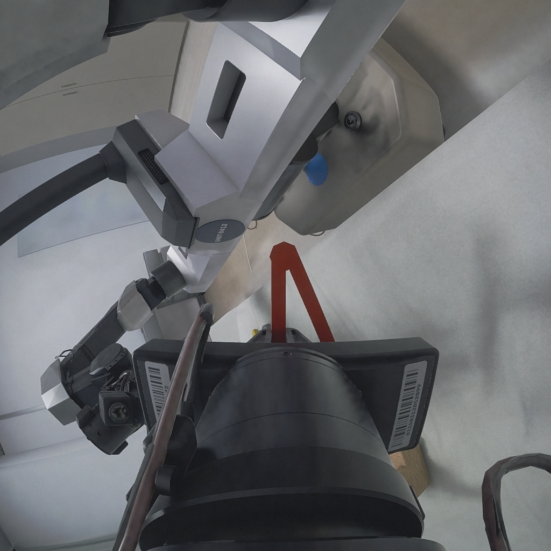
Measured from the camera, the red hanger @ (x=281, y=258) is 16.7 centimeters away.
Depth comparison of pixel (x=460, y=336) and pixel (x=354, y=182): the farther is pixel (x=354, y=182).
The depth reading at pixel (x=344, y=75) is 17.3 centimeters.
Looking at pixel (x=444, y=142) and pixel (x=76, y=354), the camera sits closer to pixel (x=444, y=142).
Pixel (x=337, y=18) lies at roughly 12.1 centimeters from the camera.
